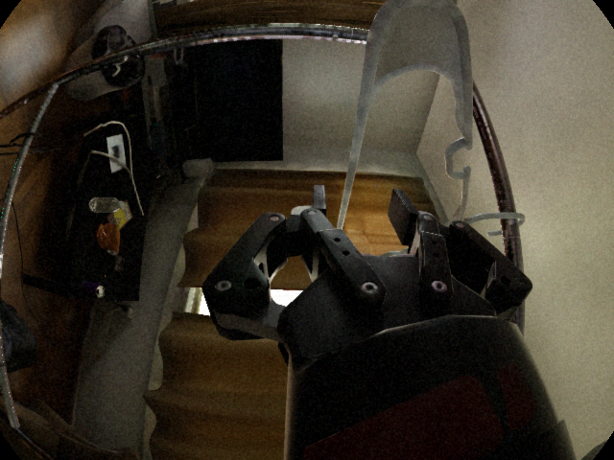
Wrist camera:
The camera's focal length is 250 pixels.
What's nearer the camera in this picture, the white coat hanger near column 410, row 41 or the clear water bottle near column 106, row 204? Answer in JSON.
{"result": "white coat hanger"}
What is the distance between the camera and the point at column 392, row 441 (cm)? A rough figure will do. Answer in JSON.
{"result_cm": 3}
Give the depth of the orange snack bag near column 111, row 235 relative to the camera. Answer in cm. A rough figure will do. Answer in JSON.
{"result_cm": 89}
please estimate depth for the purple soda can near column 97, row 291
Answer in cm. A rough figure will do. Answer in JSON.
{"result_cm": 75}
